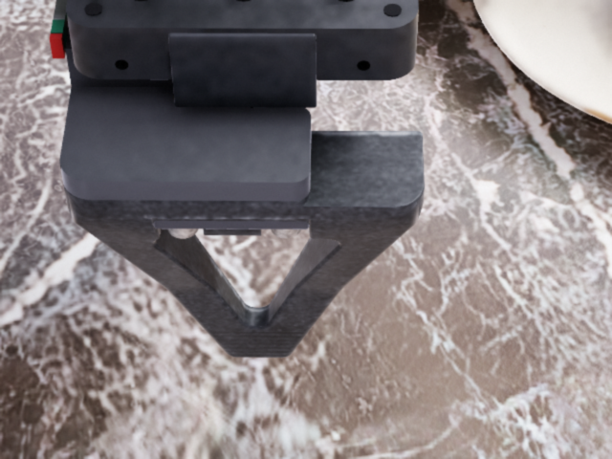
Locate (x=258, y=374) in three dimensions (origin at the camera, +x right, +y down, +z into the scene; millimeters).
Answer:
(-12, 37, 439)

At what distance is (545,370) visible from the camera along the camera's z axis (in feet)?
1.443

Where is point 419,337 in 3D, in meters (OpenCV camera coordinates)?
(0.030, 0.028, 0.447)

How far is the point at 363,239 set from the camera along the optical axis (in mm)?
330

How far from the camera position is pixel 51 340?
44.7cm

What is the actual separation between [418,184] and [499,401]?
0.415ft

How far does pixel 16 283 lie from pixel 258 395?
7.5cm

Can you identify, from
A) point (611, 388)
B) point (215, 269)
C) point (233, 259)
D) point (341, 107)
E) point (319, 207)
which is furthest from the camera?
point (341, 107)

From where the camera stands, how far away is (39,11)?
532 millimetres

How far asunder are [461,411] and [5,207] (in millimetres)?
142

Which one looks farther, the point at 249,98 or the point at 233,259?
the point at 233,259

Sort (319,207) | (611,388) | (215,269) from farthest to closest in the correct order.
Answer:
(611,388)
(215,269)
(319,207)

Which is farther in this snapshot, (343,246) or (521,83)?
(521,83)

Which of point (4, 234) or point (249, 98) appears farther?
point (4, 234)

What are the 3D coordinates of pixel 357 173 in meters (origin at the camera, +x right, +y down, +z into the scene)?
(0.010, -0.011, 0.324)

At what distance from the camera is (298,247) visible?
0.468 m

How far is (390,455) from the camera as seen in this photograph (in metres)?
0.423

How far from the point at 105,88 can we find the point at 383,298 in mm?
146

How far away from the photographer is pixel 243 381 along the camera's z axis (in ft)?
1.437

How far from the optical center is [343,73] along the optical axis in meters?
0.319

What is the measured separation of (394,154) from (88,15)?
0.063 meters

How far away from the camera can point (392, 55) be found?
316 millimetres
